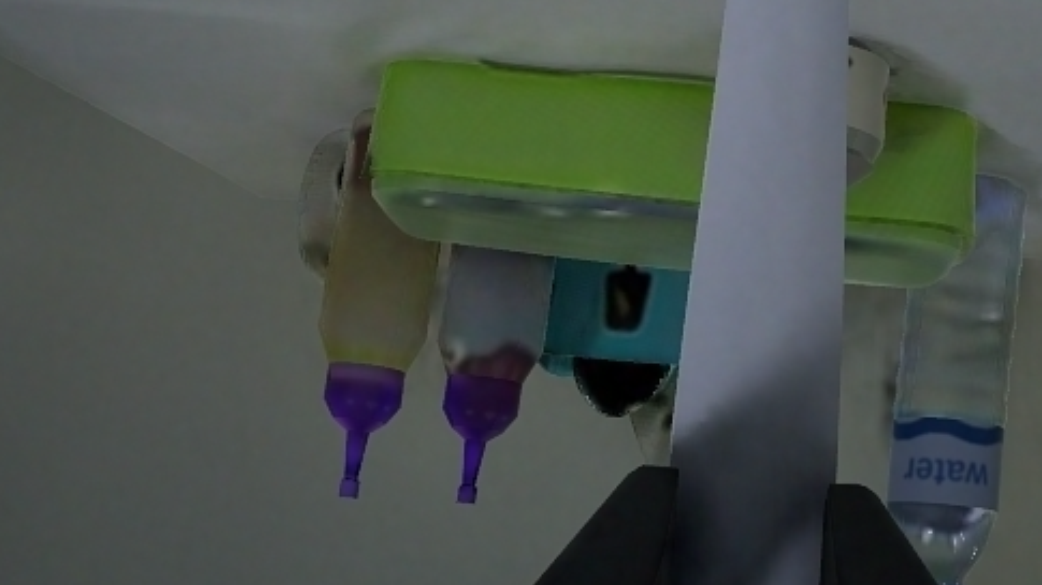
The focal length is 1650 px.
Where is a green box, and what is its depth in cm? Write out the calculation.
Pixel: (437, 125)
Opposite edges: (534, 189), (539, 71)
Size in the image = √((539 - 534)² + (189 - 71)²) = 118 px
Real size ≈ 6.0 cm
Distance from the camera = focal length × real size / size in the image = 1650 × 6.0 / 118 = 83.9 cm
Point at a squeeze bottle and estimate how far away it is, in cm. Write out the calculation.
Pixel: (368, 390)
Opposite edges: (322, 297), (429, 314)
Size in the image = √((429 - 322)² + (314 - 297)²) = 108 px
Real size ≈ 5.7 cm
Distance from the camera = focal length × real size / size in the image = 1650 × 5.7 / 108 = 87.1 cm
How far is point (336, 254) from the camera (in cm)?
88.5
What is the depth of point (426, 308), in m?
0.893
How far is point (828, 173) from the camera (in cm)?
11.4
